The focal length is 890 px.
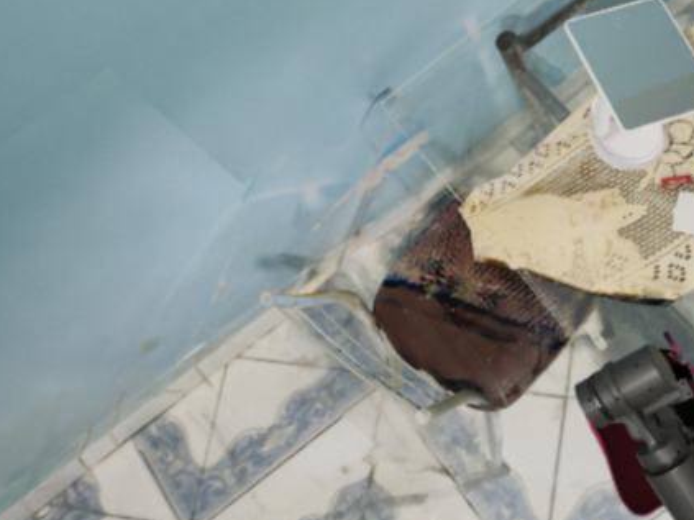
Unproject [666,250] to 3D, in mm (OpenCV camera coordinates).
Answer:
(519, -16, 1406)

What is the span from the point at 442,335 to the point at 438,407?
341 millimetres

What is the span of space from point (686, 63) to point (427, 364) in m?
0.791

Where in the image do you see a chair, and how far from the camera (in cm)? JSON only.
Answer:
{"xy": [496, 350], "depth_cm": 175.6}

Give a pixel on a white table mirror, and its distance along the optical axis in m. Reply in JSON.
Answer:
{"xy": [657, 71], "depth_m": 1.302}

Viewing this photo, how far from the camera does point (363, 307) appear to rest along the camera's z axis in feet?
6.005

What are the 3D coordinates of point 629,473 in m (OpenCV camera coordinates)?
(0.420, 0.317, 1.297)

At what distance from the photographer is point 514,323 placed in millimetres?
1761

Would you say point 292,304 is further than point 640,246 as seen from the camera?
Yes

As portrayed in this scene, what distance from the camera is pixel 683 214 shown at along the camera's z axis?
4.626ft

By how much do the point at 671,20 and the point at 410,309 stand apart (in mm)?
783

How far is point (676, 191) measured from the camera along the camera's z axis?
143.0 centimetres

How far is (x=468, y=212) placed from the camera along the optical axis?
1543 millimetres

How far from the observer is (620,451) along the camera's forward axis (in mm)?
1304

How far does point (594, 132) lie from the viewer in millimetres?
1499

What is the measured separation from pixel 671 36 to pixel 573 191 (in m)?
0.298

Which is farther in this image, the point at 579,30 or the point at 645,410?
the point at 579,30

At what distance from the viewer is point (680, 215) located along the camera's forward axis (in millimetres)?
1411

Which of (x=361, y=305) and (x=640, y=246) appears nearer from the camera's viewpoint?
(x=640, y=246)
